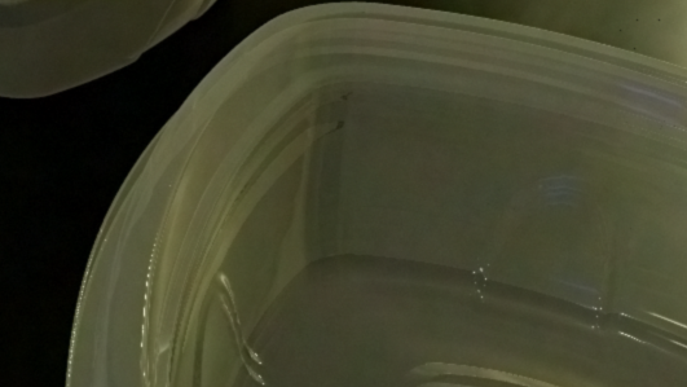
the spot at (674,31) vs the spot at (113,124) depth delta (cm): 11
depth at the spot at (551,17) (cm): 45
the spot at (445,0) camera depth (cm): 44
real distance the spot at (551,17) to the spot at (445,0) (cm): 4
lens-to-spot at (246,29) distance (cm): 40
